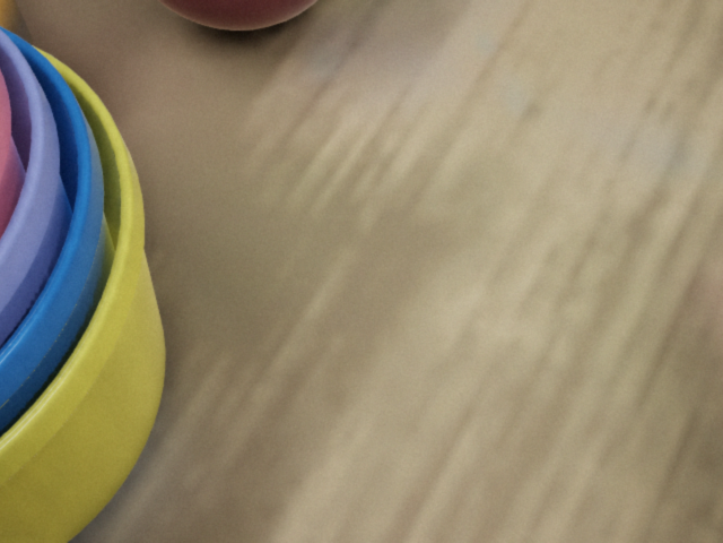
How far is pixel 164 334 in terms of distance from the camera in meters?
0.178

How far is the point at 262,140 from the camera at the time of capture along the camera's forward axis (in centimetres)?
19.9

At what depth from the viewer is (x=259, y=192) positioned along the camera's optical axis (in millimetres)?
193

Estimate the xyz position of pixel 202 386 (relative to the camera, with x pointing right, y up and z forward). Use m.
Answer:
(-0.028, -0.020, 0.172)

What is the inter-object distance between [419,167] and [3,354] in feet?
0.317

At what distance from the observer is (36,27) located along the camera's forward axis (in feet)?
0.724

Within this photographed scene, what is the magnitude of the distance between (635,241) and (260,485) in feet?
0.269

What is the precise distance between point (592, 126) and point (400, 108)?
39mm

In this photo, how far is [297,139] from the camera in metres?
0.199

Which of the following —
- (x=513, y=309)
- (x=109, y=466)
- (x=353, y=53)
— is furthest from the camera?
(x=353, y=53)

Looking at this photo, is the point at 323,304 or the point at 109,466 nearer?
the point at 109,466

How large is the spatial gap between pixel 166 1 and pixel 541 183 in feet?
0.273

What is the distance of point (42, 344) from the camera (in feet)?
0.411

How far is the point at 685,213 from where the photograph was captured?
18.3cm

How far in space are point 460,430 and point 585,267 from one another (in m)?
0.040

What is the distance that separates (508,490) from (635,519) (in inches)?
0.81

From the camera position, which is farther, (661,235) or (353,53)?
(353,53)

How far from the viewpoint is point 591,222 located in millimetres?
184

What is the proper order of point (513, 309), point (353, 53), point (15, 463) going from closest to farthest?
point (15, 463)
point (513, 309)
point (353, 53)

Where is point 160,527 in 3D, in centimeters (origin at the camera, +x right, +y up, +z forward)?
(-3.3, -4.2, 15.9)

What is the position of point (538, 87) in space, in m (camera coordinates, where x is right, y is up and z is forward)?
(0.037, 0.038, 0.202)

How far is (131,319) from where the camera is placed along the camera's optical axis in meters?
0.145

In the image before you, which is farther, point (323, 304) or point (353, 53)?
point (353, 53)
